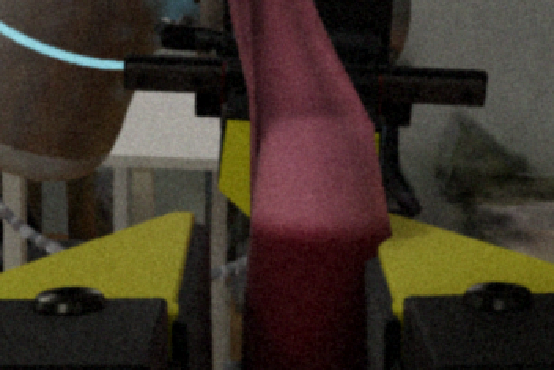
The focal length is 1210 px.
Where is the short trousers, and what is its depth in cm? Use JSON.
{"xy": [302, 273], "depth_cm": 9.5}
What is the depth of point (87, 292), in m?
0.07
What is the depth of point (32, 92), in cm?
61.5
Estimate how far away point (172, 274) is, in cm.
8.8
